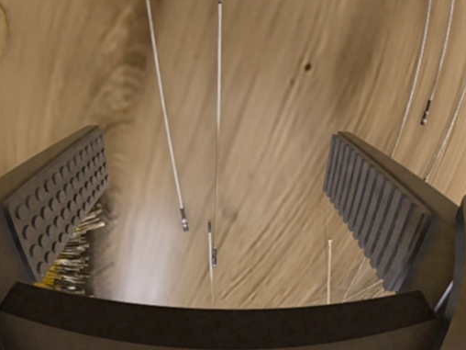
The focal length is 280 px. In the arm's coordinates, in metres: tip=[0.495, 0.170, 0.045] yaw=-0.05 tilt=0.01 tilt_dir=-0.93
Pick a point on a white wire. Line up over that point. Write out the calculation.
White wire: at (173, 163)
Going straight down, the gripper lands at: (217, 138)
Gap right in the image ≈ -0.018 m
Gap up in the image ≈ -0.012 m
Image right, in the arm's axes = (cos(yaw), sin(yaw)) = (cos(-0.05), sin(-0.05)) = (0.999, -0.050)
Image up, in the arm's axes = (-sin(yaw), cos(yaw)) = (0.050, 0.999)
Move = gap right × image right + gap up × image up = -0.018 × (0.999, -0.050) + (-0.012) × (0.050, 0.999) = (-0.019, -0.011) m
Target = tip + move = (0.495, 0.170) + (-0.019, -0.011) = (0.476, 0.159) m
Length of the move = √((-0.019)² + (-0.011)²) = 0.022 m
Lined up before the move (within 0.02 m)? 0.022 ≥ 0.02, so no
